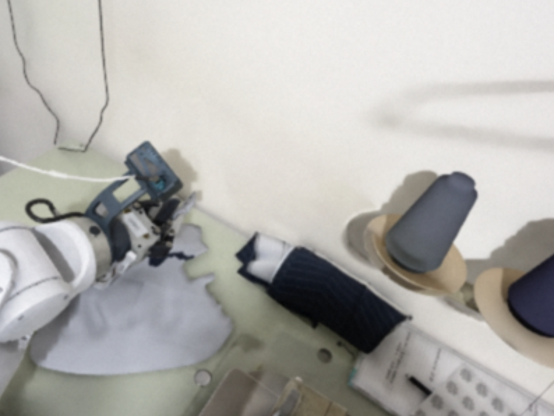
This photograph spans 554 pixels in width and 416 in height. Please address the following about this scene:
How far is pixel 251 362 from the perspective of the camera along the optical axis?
69.3cm

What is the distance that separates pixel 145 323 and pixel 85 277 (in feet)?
0.925

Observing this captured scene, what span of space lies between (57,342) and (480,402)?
2.158 ft

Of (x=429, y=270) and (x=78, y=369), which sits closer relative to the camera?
(x=429, y=270)

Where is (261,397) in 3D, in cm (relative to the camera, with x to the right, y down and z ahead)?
(-2.3, 24.5, 56.6)

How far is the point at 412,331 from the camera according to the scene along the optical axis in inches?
31.35

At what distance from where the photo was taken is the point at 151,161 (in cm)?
46.1

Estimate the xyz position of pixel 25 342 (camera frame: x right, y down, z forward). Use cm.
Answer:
(-25.9, 13.9, 41.3)

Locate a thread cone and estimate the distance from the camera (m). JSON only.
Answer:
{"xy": [419, 232], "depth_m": 0.516}

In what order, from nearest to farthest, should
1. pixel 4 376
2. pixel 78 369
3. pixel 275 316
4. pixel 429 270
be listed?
pixel 4 376
pixel 429 270
pixel 78 369
pixel 275 316

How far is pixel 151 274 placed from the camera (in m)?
0.742

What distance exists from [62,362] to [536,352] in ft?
1.977

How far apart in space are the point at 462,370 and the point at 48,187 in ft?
2.797

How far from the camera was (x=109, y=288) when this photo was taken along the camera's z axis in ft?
2.312

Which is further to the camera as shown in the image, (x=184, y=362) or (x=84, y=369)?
(x=184, y=362)

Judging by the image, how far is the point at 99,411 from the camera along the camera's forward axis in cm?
58.3

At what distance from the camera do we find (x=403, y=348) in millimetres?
767

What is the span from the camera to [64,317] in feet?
2.123
